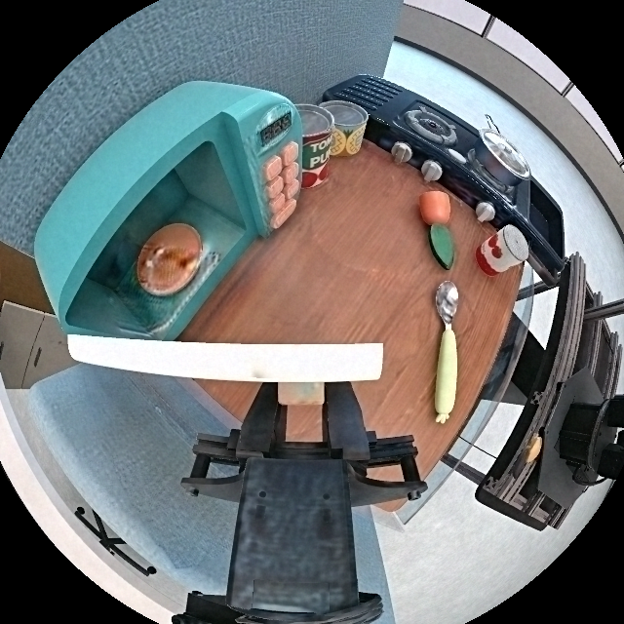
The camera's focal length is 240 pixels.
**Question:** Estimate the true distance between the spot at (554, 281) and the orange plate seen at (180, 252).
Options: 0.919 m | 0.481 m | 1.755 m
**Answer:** 0.481 m

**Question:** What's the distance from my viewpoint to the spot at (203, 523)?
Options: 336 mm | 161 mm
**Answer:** 161 mm

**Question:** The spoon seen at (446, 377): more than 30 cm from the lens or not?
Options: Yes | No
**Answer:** No

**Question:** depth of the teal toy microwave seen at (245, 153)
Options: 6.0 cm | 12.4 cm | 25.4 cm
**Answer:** 12.4 cm

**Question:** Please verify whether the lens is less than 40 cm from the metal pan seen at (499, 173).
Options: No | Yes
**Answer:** Yes

